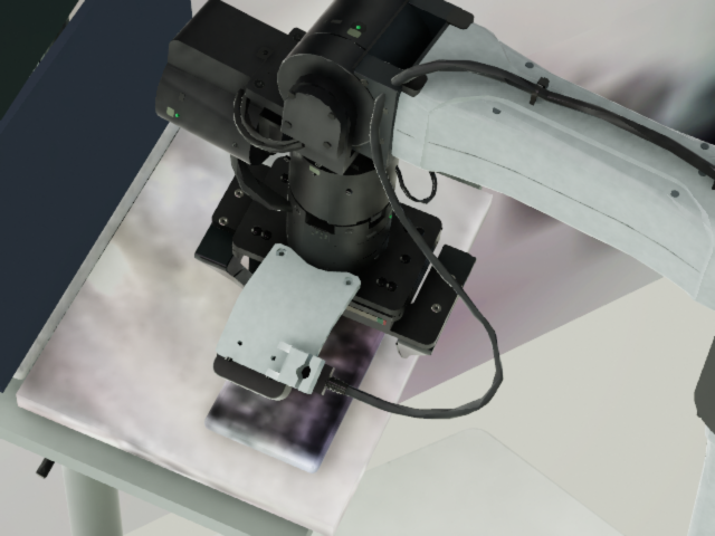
Compute the depth of point 292,251 in camera coordinates. In centimeters, please.
111.9
Distance of point 274,117 from the lens in centimeters?
104.3
Out of point 45,178 and point 520,479, which is closer in?
point 45,178
